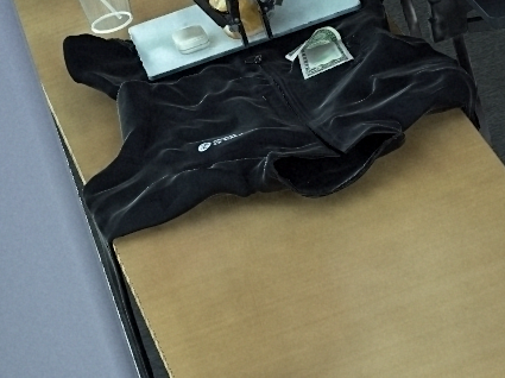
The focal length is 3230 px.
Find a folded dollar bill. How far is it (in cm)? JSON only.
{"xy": [314, 52], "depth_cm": 423.8}
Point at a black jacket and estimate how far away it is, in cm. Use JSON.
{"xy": [185, 133], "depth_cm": 411.1}
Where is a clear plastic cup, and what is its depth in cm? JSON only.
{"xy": [101, 2], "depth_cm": 453.0}
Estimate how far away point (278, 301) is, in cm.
372.8
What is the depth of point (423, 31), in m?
5.972
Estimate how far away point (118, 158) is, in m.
4.112
